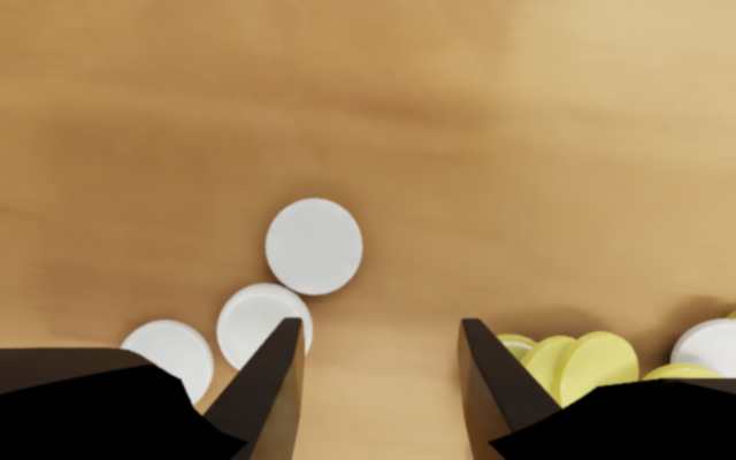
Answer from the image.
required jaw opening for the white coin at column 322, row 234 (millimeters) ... 28
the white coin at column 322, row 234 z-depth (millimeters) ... 168
